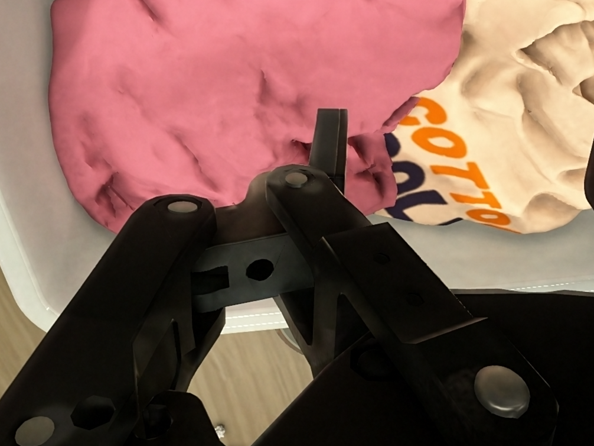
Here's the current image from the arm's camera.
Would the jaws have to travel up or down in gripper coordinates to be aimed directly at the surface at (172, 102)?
Down
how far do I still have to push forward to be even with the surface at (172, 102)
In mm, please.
143mm
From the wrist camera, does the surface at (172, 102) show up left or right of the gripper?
Left
